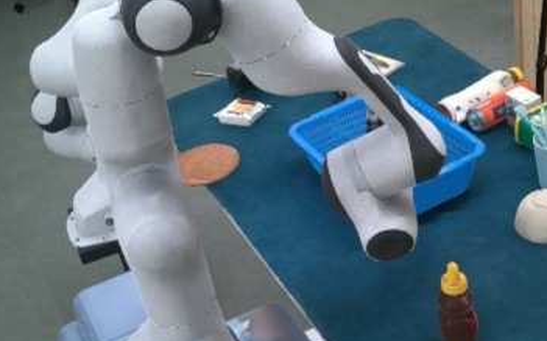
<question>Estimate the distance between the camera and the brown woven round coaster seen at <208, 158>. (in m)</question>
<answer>Roughly 2.2 m.</answer>
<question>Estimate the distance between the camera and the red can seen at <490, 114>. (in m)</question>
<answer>Roughly 2.1 m.</answer>
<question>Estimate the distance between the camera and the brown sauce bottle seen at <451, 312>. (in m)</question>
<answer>Roughly 1.5 m.</answer>
